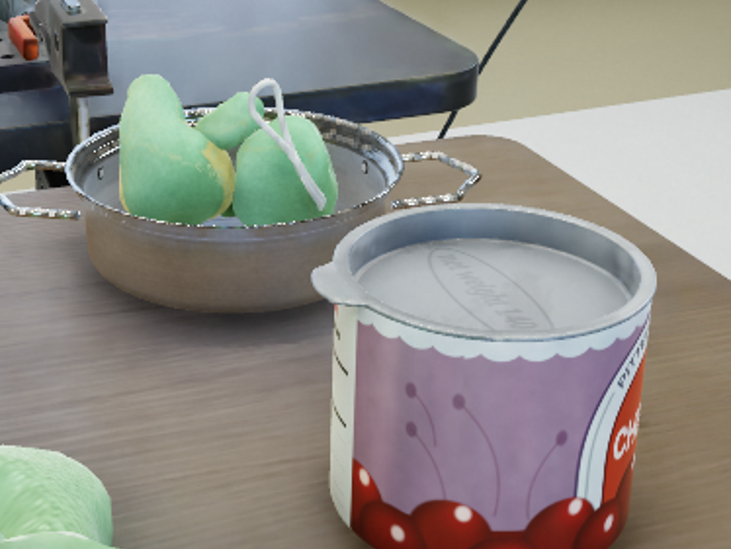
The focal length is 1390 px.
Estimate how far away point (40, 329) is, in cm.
37.9
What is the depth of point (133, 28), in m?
0.637
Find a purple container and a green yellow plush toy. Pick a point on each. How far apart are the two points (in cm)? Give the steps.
Purple container: pixel (462, 464), depth ≈ 26.8 cm
Green yellow plush toy: pixel (153, 174), depth ≈ 39.8 cm
Difference across the image ≈ 9.1 cm
Depth difference = 39.8 − 26.8 = 13.0 cm
Distance = √(difference across the image² + depth difference²) = √(9.1² + 13.0²) = 15.9 cm
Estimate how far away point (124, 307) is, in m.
0.391
